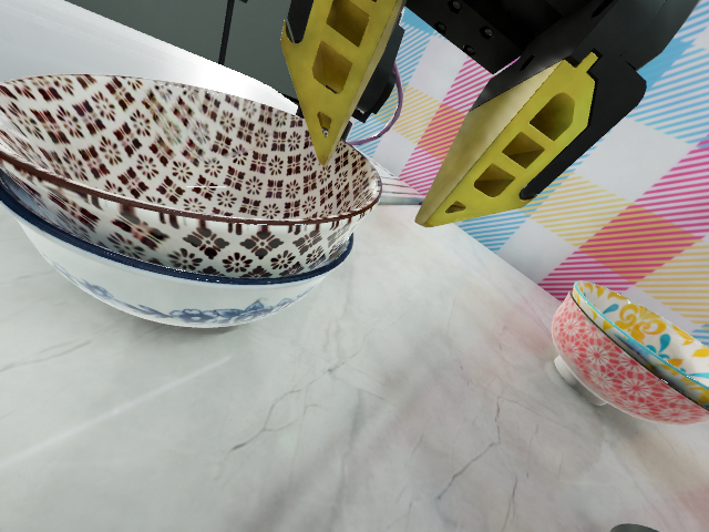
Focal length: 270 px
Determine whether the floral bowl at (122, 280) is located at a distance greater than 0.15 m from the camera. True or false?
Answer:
false
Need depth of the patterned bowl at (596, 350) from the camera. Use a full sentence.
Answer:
Seen from the camera, the patterned bowl at (596, 350) lies at a depth of 0.193 m.
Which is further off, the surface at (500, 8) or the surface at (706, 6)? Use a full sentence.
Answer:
Of the surface at (500, 8) and the surface at (706, 6), the one sitting further away is the surface at (706, 6).
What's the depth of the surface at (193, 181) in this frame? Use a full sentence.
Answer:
The camera depth at the surface at (193, 181) is 0.137 m.
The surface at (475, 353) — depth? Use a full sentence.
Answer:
Looking through the camera, the surface at (475, 353) is about 0.203 m away.
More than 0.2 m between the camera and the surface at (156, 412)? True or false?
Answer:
false
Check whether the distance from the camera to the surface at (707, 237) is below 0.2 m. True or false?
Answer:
false
